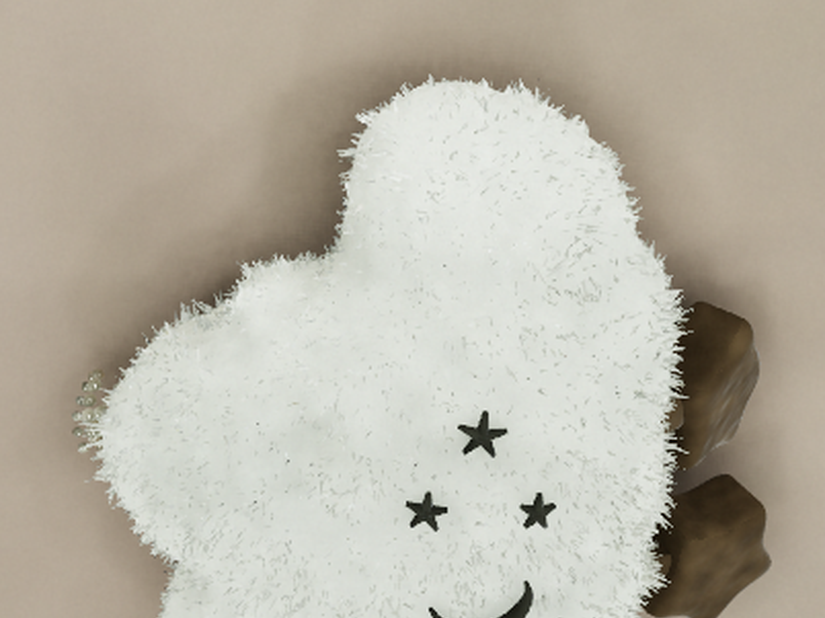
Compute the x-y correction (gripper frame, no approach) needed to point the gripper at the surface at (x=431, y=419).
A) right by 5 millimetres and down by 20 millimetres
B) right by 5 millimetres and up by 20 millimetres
B)
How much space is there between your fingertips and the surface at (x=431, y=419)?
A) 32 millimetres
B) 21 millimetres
B)
